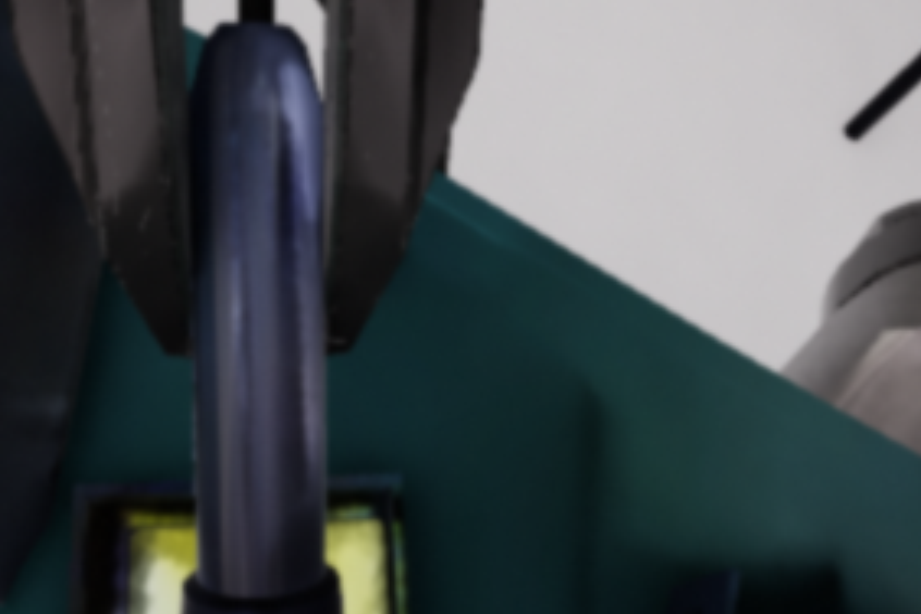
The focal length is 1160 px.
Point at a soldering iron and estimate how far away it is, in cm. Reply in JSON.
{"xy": [243, 129], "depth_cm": 13.1}
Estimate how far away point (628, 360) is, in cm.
32.0
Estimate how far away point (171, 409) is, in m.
0.292
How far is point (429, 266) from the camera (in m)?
0.319
